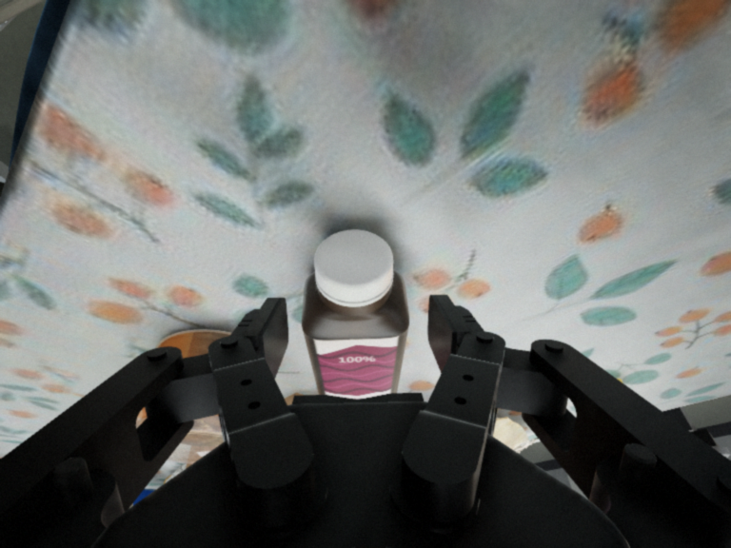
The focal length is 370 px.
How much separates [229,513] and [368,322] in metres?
0.123

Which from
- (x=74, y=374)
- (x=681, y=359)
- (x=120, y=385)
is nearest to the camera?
(x=120, y=385)

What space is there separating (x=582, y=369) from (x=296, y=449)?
0.076 meters

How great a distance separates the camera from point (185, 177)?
0.157 metres

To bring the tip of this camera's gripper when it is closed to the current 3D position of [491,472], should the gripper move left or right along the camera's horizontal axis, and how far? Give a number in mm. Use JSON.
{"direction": "right", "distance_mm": 26}

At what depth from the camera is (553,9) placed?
0.385ft

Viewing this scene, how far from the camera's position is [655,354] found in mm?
315

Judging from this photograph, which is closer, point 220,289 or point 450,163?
point 450,163

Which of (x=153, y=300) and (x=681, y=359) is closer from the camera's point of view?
(x=153, y=300)

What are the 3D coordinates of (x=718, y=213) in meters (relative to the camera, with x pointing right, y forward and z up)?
(0.180, 0.188, 0.031)

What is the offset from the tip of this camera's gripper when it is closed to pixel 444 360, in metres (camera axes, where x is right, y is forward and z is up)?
(0.031, -0.026, -0.011)

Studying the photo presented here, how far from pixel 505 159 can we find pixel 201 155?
0.418 ft

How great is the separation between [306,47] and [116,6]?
56 mm

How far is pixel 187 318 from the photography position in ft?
0.800

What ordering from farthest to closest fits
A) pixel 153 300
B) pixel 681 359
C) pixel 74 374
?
pixel 681 359 > pixel 74 374 > pixel 153 300

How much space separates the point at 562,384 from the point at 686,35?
0.126 meters

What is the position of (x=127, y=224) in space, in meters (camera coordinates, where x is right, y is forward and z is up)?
(-0.113, 0.175, 0.024)

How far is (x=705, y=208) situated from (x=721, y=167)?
0.087ft

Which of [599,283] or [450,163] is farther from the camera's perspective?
[599,283]

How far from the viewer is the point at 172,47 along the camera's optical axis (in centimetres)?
11.9

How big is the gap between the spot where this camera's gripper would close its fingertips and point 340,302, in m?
0.015

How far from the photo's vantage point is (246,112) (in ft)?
0.450

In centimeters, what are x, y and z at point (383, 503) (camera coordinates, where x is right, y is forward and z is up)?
(0.3, 6.0, -3.8)

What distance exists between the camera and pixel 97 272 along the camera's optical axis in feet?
0.663

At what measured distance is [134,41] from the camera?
11.7 cm

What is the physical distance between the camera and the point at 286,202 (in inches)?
6.75

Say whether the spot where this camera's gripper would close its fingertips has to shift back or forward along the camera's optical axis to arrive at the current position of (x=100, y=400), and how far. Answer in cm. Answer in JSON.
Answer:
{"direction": "back", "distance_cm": 6.9}
